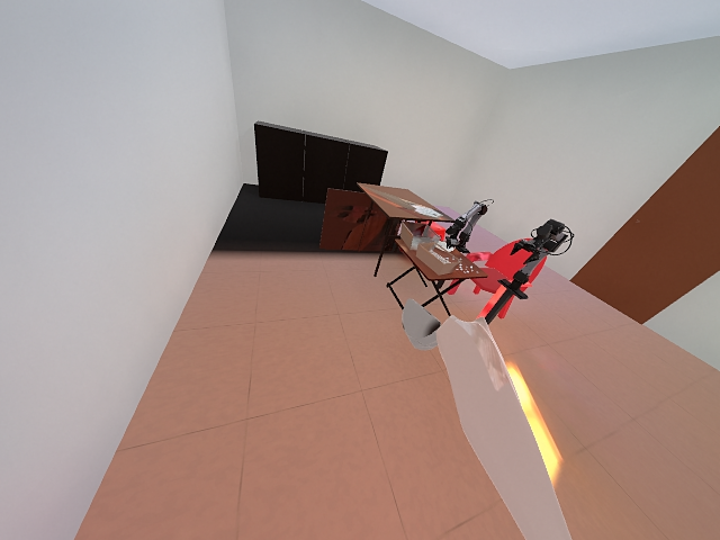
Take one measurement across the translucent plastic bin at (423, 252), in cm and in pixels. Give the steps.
Actual span ≈ 32.5 cm
Edge pixels: (418, 245), (454, 271)
Span in pixels = √((454 - 418)² + (271 - 245)²) = 44 px
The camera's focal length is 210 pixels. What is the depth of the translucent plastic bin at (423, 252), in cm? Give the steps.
Distance from the camera = focal length × actual span / span in pixels = 210 × 32.5 / 44 = 155.1 cm
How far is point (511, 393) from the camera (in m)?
1.092
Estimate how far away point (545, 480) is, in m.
0.890
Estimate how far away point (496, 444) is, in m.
0.877
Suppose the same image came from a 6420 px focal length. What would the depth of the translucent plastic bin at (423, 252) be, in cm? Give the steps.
Distance from the camera = focal length × actual span / span in pixels = 6420 × 32.5 / 44 = 4742.0 cm
